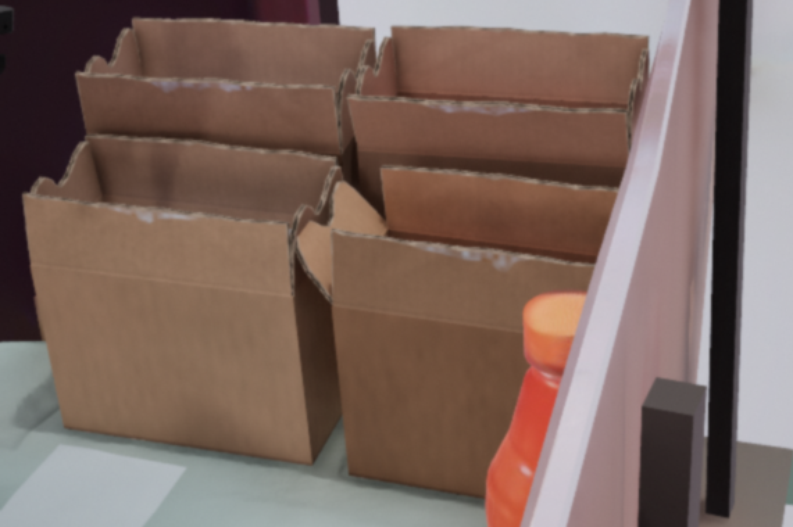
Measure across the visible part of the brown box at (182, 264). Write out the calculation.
Actual span ≈ 22.2 cm
Edge pixels: (182, 140), (182, 446)
Span in pixels = 446 - 140 = 306 px
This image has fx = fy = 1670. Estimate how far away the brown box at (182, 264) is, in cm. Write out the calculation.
Distance = focal length · actual span / span in pixels = 1670 · 22.2 / 306 = 121.2 cm
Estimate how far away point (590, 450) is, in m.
0.619
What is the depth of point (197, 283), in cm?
113.3
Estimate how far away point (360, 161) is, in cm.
121.0
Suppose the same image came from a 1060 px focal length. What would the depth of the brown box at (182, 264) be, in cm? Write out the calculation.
Distance = focal length · actual span / span in pixels = 1060 · 22.2 / 306 = 76.9 cm
